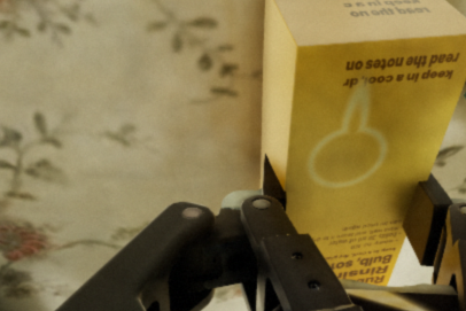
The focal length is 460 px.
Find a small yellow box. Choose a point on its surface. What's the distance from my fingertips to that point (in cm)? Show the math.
Where the fingertips would meet: pixel (338, 178), depth ≈ 17.2 cm
Small yellow box: pixel (334, 49), depth ≈ 10.7 cm
Ahead = object depth - fingertip depth = 10.7 - 17.2 = -6.5 cm
Right of the fingertips ≈ -1.2 cm
Down from the fingertips ≈ -3.4 cm
Distance = sqrt(ahead^2 + right^2 + down^2) = sqrt((-6.5)^2 + (-1.2)^2 + (-3.4)^2) = 7.4 cm
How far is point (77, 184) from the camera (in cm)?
16.5
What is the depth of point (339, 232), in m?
0.156
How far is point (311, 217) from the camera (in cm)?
14.8
